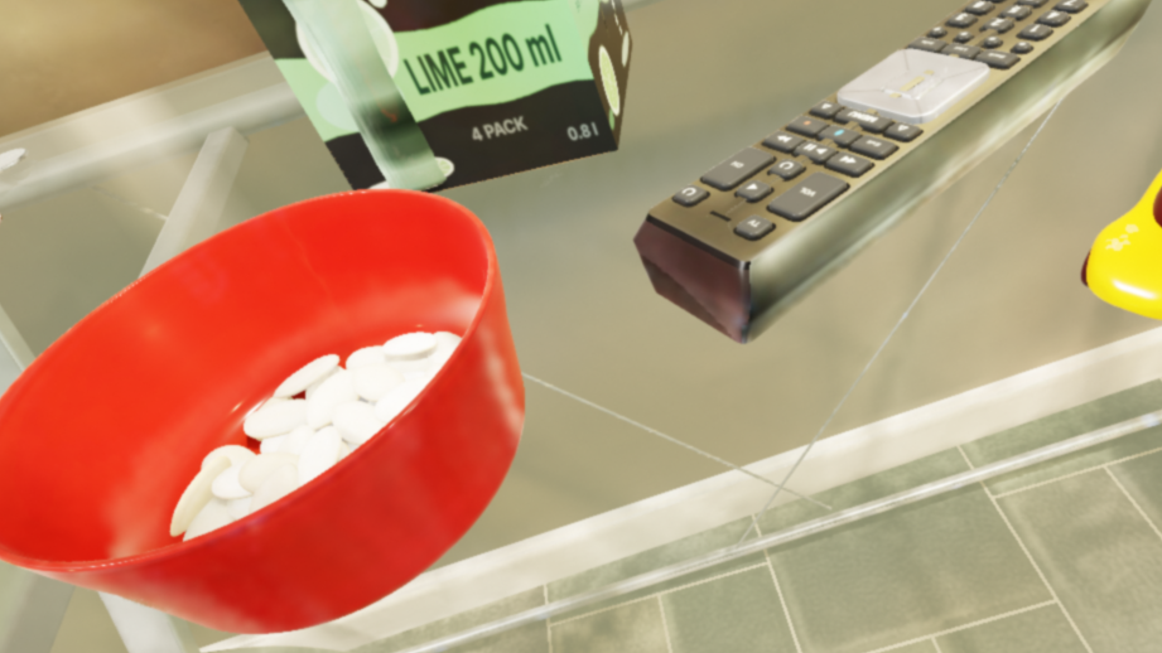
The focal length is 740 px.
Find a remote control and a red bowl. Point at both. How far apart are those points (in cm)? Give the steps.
Remote control: at (808, 217), depth ≈ 19.0 cm
Red bowl: at (93, 470), depth ≈ 18.2 cm
Difference across the image ≈ 18.9 cm
Depth difference = 19.0 - 18.2 = 0.8 cm
Distance = sqrt(difference across the image^2 + depth difference^2) = sqrt(18.9^2 + 0.8^2) = 18.9 cm
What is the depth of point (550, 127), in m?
0.29
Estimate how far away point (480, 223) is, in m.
0.18
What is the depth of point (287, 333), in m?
0.23
